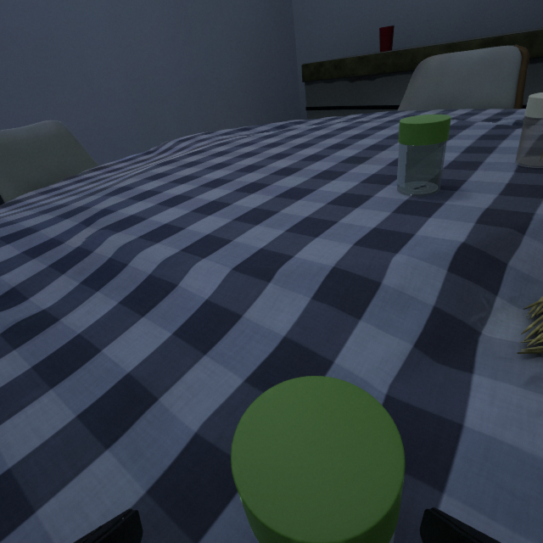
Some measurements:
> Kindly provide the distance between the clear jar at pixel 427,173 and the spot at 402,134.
5.0cm
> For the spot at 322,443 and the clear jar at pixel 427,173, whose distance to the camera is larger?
the clear jar at pixel 427,173
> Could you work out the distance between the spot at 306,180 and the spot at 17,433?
41.9cm
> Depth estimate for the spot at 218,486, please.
17.1cm
